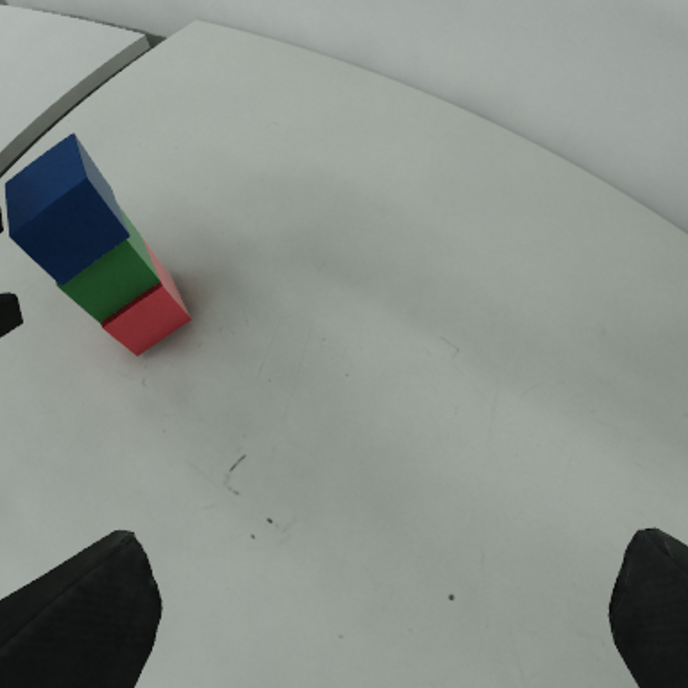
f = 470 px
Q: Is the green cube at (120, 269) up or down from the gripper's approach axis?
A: up
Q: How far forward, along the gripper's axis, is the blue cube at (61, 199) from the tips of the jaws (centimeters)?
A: 13.2 cm
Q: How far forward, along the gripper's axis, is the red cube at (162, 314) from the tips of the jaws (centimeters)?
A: 22.8 cm
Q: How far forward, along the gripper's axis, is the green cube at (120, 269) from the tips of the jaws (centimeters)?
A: 18.7 cm
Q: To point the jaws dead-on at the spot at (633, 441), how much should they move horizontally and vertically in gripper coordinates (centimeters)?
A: 15.9 cm to the right and 6.8 cm down
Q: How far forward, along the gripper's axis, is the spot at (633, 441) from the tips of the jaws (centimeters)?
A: 19.2 cm
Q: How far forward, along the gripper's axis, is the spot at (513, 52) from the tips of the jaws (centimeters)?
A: 30.5 cm
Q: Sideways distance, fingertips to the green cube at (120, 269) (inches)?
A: 6.2 in to the left
